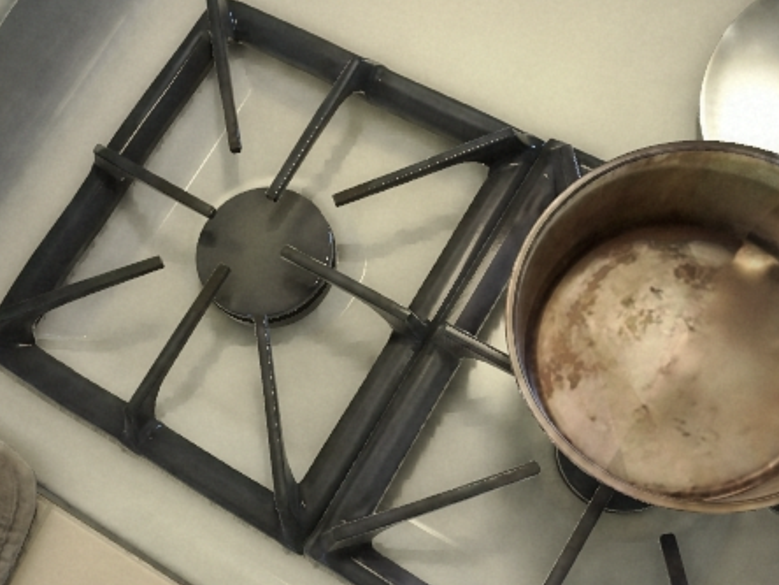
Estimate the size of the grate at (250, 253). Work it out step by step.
Real size: about 25.5 cm
Endpoints: (133, 453), (367, 57)
Size in the image = sqrt((367 - 133)^2 + (453 - 57)^2) = 460 px
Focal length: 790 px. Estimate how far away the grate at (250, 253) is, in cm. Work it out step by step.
Distance from the camera = focal length * real size / size in the image = 790 * 25.5 / 460 = 43.8 cm
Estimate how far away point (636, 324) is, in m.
0.386
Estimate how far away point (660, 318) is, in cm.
38.5
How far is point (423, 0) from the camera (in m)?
0.478
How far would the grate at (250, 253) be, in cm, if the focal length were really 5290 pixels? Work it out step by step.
Distance from the camera = focal length * real size / size in the image = 5290 * 25.5 / 460 = 293.2 cm
